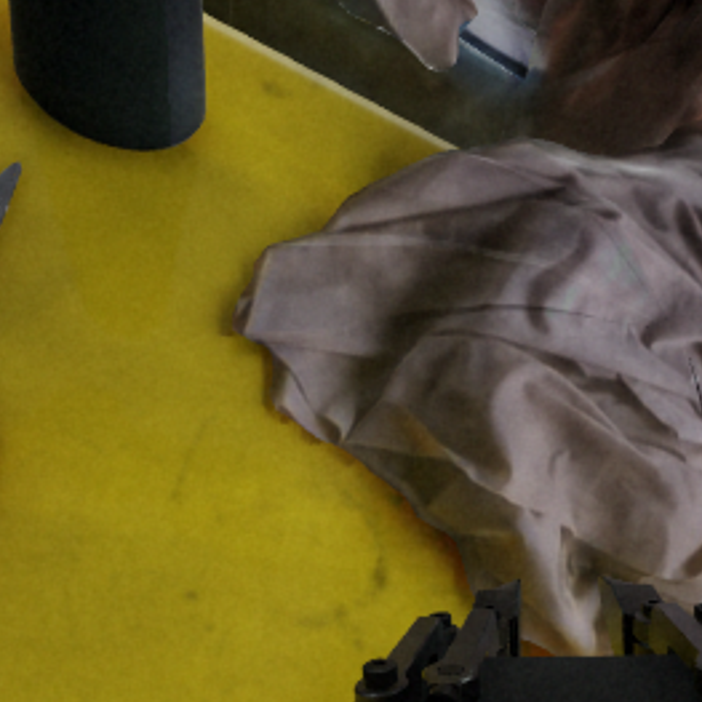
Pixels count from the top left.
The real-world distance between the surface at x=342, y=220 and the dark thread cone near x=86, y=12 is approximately 11 cm.
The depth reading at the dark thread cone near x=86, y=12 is 29 cm.
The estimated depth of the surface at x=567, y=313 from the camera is 27 cm.
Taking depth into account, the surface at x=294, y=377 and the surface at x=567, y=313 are 12 cm apart.
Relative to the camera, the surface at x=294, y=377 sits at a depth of 29 cm.
